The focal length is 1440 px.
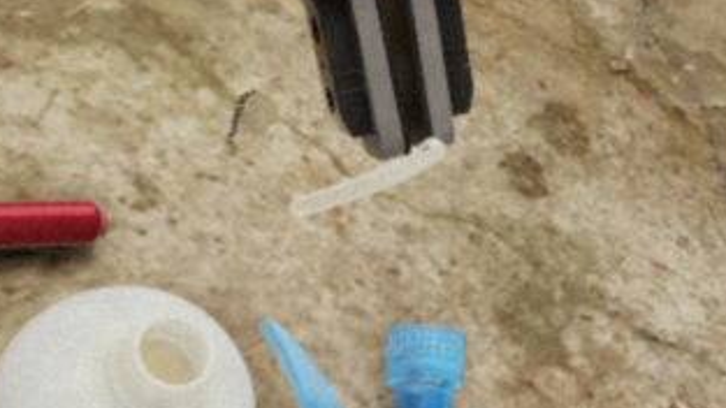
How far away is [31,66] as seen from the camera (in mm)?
544

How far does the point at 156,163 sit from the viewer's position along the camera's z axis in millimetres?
547

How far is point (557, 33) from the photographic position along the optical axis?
26.49 inches

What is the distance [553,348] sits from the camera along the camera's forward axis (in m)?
0.58

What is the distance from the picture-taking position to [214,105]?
0.57 metres

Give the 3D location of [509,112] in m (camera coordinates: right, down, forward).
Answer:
(0.065, -0.041, 0.635)

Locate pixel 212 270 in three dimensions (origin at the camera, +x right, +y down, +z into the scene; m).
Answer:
(-0.055, 0.024, 0.535)

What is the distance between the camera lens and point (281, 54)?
1.958 feet

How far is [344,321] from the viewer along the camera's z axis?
54.7 cm

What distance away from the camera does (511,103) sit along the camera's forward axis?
63.8 centimetres

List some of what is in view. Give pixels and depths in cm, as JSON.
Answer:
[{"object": "red thread spool", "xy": [49, 221], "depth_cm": 49.9}, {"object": "clear tube", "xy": [318, 200], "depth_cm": 38.3}]

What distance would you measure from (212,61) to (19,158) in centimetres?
9.2
